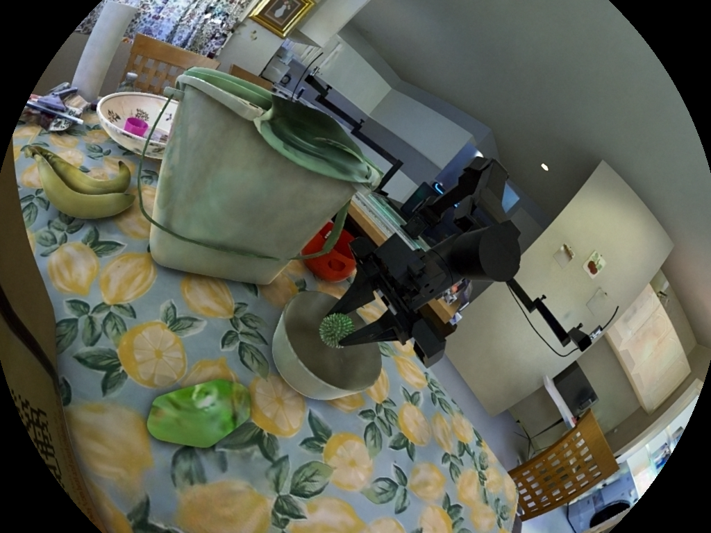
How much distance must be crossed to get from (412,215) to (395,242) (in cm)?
80.0

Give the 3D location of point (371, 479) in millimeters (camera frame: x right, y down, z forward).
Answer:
(20, 260, 233)

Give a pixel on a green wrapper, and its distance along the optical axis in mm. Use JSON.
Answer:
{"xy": [223, 404], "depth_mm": 198}

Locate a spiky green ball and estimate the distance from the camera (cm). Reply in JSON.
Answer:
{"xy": [333, 331], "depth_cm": 28.9}

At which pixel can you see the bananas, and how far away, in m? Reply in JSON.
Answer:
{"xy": [82, 198], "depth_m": 0.176}

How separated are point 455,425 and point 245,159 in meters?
0.548

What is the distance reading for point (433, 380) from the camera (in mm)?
483

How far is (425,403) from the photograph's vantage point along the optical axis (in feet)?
1.339

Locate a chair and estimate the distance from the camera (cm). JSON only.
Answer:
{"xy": [590, 426], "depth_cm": 54.9}

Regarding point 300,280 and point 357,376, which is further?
point 300,280

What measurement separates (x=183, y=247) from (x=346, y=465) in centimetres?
31.6

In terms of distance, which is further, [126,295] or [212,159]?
[126,295]

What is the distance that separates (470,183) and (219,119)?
517 mm

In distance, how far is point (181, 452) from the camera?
140 mm

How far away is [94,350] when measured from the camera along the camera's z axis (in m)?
0.136

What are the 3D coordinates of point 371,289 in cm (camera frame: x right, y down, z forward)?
(2.1, 3.0, 32.6)

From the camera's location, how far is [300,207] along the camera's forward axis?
27.2 cm

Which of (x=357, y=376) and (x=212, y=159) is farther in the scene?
(x=357, y=376)

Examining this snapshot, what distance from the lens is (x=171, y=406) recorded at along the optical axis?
0.160 metres

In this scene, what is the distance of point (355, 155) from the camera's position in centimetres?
21.9

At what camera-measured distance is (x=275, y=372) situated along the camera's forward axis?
0.910ft
